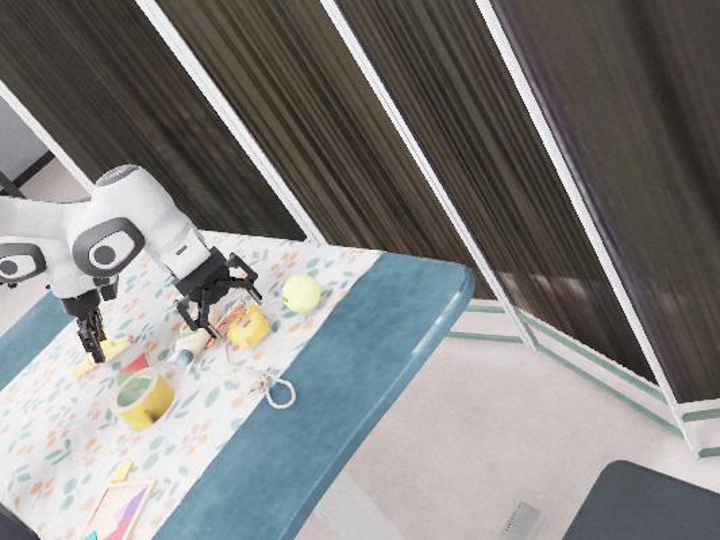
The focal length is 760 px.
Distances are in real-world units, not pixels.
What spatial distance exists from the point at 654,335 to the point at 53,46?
1820mm

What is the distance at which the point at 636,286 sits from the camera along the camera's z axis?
129.9 centimetres

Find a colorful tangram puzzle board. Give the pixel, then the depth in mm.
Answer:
(100, 513), 1216 mm

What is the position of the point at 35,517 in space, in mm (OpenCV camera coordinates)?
(-560, 428, 1311)

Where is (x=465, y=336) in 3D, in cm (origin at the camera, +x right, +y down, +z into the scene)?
(30.4, 19.3, 219.2)

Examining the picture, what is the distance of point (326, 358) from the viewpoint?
1214 millimetres

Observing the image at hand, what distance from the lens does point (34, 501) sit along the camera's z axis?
4.436ft

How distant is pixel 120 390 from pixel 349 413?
0.51m

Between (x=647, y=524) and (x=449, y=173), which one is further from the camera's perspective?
(x=449, y=173)

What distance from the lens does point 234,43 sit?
5.795 feet

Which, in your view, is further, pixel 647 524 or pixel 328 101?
pixel 328 101

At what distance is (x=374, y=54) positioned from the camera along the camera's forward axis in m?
1.52

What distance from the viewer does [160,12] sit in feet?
5.95

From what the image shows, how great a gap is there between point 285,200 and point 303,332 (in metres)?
0.89

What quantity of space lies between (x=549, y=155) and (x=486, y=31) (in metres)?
0.23

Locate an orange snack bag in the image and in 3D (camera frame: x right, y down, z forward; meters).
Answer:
(243,307), at (-0.212, 0.068, 1.384)

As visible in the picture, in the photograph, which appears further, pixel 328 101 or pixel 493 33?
pixel 328 101

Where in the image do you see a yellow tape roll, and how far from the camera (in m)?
(145, 405), 1.316 m

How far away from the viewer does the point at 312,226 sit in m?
2.17

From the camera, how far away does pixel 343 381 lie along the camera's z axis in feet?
3.77

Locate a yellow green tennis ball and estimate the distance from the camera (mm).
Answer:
(303, 288), 1300 mm
